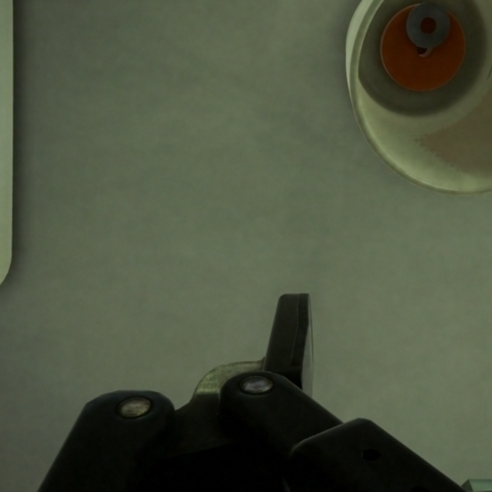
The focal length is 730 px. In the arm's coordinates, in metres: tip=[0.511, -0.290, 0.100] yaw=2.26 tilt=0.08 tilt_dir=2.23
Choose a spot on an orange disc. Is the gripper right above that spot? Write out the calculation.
Orange disc: at (397, 45)
Going straight down, the gripper lands at: (371, 140)
Gap right in the picture ≈ 0.008 m
Gap up in the picture ≈ 0.045 m
Picture right, in the arm's axes = (cos(yaw), sin(yaw)) = (cos(2.26), sin(2.26)) = (-0.636, 0.772)
Picture up, in the arm's axes = (-sin(yaw), cos(yaw)) = (-0.772, -0.636)
Move = gap right * picture right + gap up * picture up = 0.008 * (-0.636, 0.772) + 0.045 * (-0.772, -0.636) = (-0.040, -0.022) m
New position = tip + move = (0.511, -0.290) + (-0.040, -0.022) = (0.471, -0.312) m
Length of the move = sqrt((-0.040)^2 + (-0.022)^2) = 0.046 m
Lined up (within 0.02 m)? 0.046 >= 0.02, so no
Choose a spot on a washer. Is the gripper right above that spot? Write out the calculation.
Washer: at (428, 41)
Going straight down, the gripper lands at: (371, 140)
Gap right in the picture ≈ 0.021 m
Gap up in the picture ≈ 0.047 m
Picture right, in the arm's axes = (cos(yaw), sin(yaw)) = (cos(2.26), sin(2.26)) = (-0.636, 0.772)
Picture up, in the arm's axes = (-sin(yaw), cos(yaw)) = (-0.772, -0.636)
Move = gap right * picture right + gap up * picture up = 0.021 * (-0.636, 0.772) + 0.047 * (-0.772, -0.636) = (-0.050, -0.014) m
New position = tip + move = (0.511, -0.290) + (-0.050, -0.014) = (0.461, -0.304) m
Length of the move = sqrt((-0.050)^2 + (-0.014)^2) = 0.052 m
Lined up (within 0.02 m)? 0.052 >= 0.02, so no
